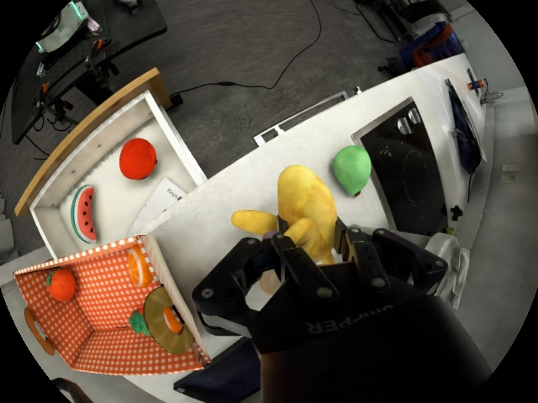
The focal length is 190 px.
Q: I need the distance from the fingertips to the red plush toy at <137, 166>. (in centimetres)
A: 30.8
Q: Lateral offset, tool tip to the green plush toy at <351, 171> in centimetres? Use signs: + is right.
A: +9.2
Q: which way in the cam pic up or down so the jaws face the green plush toy at <351, 171>
A: up
Q: How far must you still advance to be level with the green plush toy at <351, 171> in centimetres?
A: 11.1
